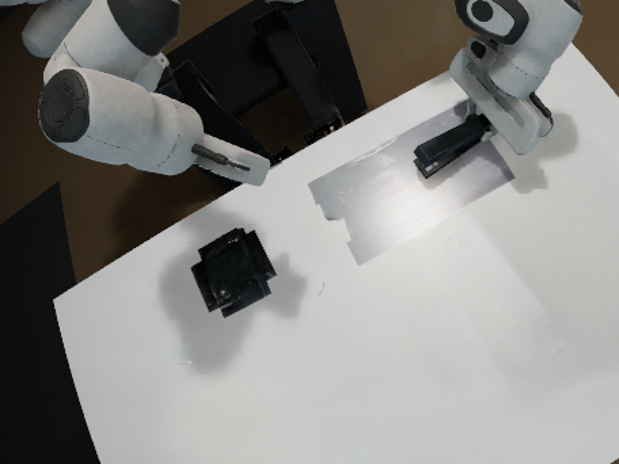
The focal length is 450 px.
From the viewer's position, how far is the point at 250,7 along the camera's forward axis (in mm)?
1388

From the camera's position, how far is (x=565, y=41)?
19.94 inches

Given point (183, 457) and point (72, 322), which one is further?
point (72, 322)

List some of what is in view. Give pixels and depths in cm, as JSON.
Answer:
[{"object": "black stapler", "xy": [444, 147], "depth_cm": 70.3}]

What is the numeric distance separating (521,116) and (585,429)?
0.518 metres

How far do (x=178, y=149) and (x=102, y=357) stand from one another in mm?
607

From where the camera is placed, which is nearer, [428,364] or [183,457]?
[428,364]

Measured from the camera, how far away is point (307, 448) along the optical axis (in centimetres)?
70.7

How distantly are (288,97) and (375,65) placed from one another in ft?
1.243

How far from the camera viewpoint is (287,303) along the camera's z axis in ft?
2.575

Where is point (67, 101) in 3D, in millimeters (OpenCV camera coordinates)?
(-216, -116, 347)

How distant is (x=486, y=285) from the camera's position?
27.66 inches

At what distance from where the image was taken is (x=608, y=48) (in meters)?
1.464

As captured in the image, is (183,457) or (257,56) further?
(257,56)

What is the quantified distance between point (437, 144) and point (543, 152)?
0.709 ft

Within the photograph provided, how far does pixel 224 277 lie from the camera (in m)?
0.829

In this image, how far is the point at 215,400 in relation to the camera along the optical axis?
0.771m

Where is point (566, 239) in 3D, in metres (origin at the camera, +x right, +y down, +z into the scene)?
(0.441, 0.016, 0.682)
